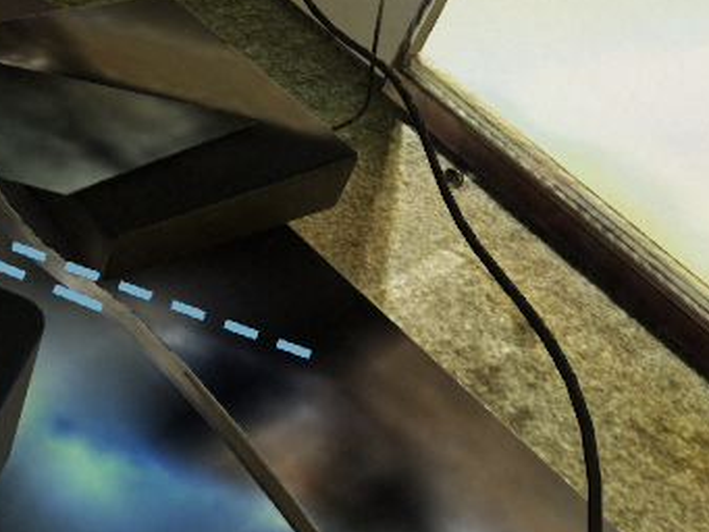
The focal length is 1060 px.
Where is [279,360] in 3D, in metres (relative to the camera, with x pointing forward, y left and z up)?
(0.369, 0.026, -0.033)

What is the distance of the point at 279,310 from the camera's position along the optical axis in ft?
1.267

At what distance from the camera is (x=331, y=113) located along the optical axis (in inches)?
78.56

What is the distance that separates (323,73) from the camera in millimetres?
2083

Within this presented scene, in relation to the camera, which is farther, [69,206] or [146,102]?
[146,102]

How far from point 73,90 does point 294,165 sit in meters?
0.089

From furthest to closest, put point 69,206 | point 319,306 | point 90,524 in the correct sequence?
point 319,306
point 69,206
point 90,524

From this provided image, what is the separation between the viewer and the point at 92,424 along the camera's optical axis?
31.9cm

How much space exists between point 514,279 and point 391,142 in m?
0.358

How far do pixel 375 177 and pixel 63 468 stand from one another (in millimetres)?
1617

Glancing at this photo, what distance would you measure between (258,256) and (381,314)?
5.1 cm

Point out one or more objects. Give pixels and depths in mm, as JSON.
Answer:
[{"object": "flat rectangular box", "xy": [202, 185], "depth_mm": 381}]

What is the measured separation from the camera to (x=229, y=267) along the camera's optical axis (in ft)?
1.287

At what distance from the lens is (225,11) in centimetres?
211.2

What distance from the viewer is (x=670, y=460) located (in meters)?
1.676

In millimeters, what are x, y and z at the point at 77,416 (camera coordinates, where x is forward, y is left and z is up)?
(319, 85, -47)

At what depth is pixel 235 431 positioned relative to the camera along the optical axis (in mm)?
286

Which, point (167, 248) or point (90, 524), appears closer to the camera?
point (90, 524)
